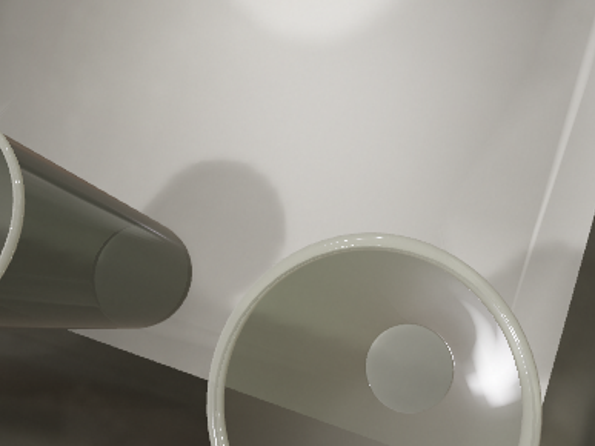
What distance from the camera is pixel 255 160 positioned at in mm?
300

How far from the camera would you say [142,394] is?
24.2cm

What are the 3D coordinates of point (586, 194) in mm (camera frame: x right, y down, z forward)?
(128, -13, 256)

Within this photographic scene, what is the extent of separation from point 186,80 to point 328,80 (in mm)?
76

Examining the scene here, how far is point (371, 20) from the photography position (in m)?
0.302

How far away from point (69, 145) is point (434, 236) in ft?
0.652

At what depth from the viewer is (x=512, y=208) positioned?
0.267 meters

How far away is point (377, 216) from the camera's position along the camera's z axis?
0.280 m

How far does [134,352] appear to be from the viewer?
284mm

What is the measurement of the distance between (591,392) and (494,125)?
130 millimetres

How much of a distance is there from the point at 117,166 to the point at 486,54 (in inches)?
7.69

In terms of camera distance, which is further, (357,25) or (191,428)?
(357,25)

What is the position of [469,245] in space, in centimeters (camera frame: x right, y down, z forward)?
(8.0, 1.0, 26.8)

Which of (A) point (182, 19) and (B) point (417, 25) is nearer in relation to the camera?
(B) point (417, 25)

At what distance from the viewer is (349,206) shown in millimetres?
284

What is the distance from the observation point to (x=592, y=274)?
0.778 ft

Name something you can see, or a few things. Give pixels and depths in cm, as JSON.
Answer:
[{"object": "drinking glass", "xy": [36, 257], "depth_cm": 17.4}]
